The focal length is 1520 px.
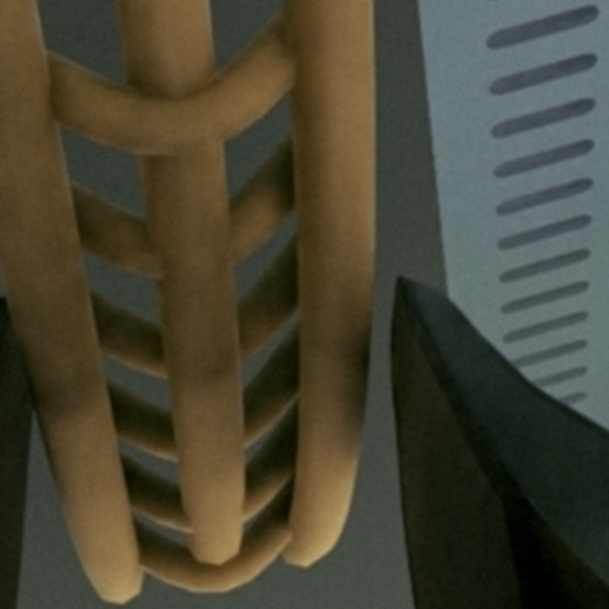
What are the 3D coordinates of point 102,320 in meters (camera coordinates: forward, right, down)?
(0.136, -0.018, 0.001)

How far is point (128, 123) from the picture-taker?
0.107 metres

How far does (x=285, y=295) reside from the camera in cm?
13.8

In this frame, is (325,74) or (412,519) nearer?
(325,74)

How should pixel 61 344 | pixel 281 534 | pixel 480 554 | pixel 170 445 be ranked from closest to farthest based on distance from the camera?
pixel 480 554, pixel 61 344, pixel 170 445, pixel 281 534

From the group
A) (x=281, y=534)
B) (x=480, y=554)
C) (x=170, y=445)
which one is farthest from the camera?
(x=281, y=534)

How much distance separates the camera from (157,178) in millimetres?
114

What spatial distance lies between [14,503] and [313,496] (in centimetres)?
3.2

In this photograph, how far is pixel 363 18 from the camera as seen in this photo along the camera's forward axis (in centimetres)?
10.8

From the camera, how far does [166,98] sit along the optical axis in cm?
10.8

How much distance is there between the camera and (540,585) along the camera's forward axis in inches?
3.54

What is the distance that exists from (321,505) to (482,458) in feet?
0.204

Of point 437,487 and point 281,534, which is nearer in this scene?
point 437,487

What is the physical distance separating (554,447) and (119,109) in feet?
0.126

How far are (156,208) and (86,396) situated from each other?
0.022 meters

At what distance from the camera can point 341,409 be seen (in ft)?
0.460

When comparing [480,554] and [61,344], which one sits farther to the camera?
[61,344]

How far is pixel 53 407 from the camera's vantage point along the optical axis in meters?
0.131

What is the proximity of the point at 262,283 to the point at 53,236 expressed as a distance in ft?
0.092

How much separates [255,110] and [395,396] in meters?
0.051

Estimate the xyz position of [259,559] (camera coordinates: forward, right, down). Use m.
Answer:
(0.176, -0.005, 0.029)

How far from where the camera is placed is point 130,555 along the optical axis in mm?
165

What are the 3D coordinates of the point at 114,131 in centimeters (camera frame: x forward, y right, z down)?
(10.8, -1.4, -1.2)
